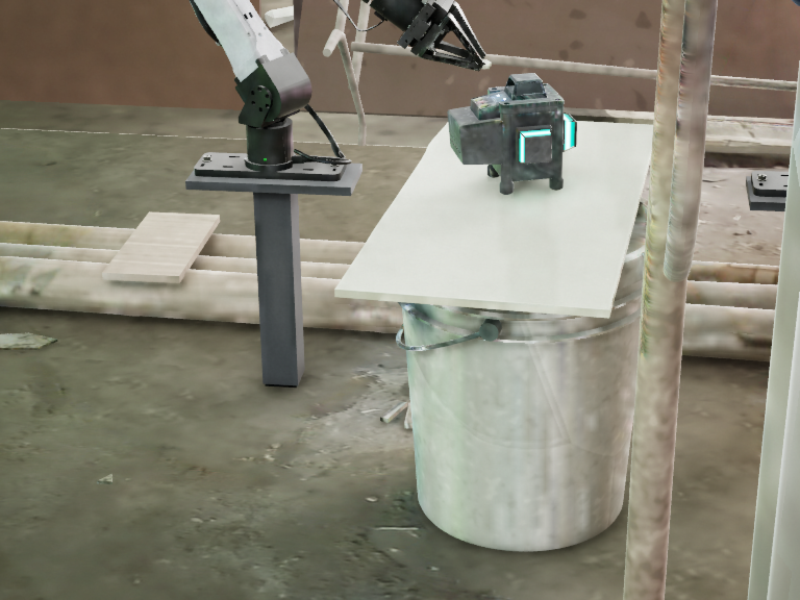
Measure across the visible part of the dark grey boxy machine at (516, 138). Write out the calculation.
Physical size ≈ 12.3 cm
Edge pixels: (488, 89), (539, 178)
Size in the image = √((539 - 488)² + (178 - 89)²) = 103 px
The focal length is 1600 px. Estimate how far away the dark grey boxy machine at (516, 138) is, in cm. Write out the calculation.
Distance = focal length × physical size / size in the image = 1600 × 12.3 / 103 = 191.1 cm
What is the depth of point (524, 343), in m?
1.75
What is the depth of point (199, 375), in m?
2.31
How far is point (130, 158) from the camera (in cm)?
316.0
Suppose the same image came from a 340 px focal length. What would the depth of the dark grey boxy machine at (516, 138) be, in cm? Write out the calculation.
Distance = focal length × physical size / size in the image = 340 × 12.3 / 103 = 40.6 cm
